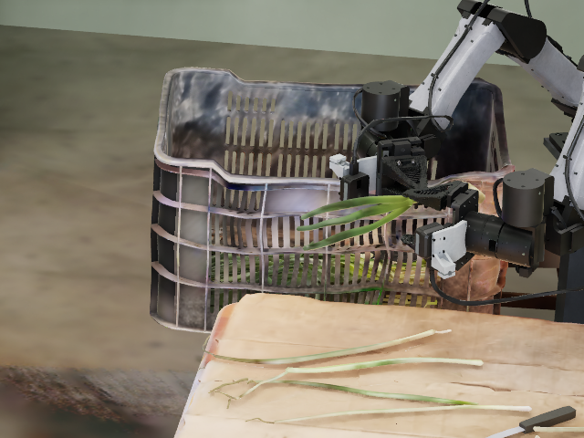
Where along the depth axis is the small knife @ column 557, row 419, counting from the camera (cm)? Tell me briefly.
Looking through the camera, the small knife @ column 557, row 419 is about 290 centimeters away.
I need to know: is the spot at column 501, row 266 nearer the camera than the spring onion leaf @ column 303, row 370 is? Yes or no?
No
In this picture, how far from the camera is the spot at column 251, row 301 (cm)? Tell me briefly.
The spot at column 251, row 301 sits 322 centimeters from the camera.
